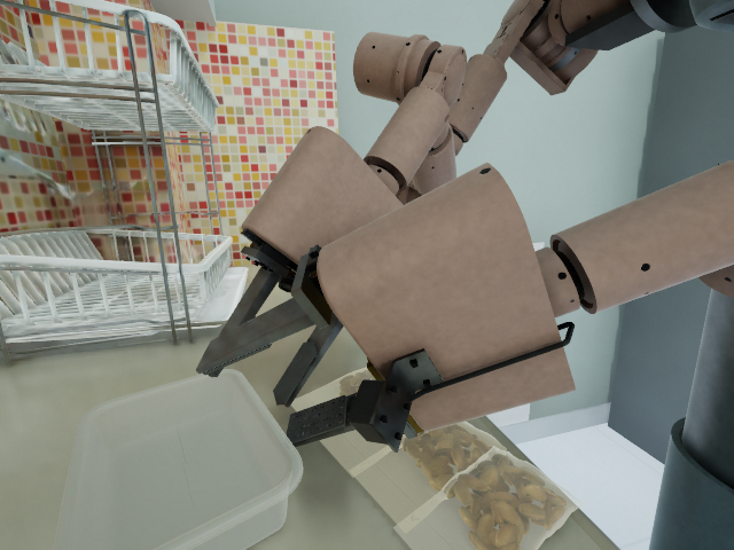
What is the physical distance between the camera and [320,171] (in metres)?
0.251

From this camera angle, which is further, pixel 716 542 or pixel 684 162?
pixel 684 162

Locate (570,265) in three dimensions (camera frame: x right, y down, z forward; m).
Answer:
(0.103, -0.005, 0.175)

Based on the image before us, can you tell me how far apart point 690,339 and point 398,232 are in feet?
5.327

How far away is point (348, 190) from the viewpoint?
0.874 feet

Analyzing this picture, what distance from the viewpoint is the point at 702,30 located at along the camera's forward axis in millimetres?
1150

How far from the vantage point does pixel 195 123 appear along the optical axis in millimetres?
682

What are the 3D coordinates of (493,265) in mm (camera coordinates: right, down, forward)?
(56, -4, 152)

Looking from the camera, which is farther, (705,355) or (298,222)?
(705,355)

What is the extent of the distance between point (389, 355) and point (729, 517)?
1.333 ft

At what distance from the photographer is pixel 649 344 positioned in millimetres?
1402

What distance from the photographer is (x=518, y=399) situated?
20.4 centimetres

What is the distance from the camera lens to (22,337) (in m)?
0.436

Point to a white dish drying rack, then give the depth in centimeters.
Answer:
(184, 95), 50.7 centimeters

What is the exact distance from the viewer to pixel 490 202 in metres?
0.144

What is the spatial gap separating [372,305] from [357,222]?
12.6cm

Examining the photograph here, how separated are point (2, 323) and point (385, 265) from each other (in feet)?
1.844

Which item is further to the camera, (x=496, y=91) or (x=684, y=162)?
(x=684, y=162)
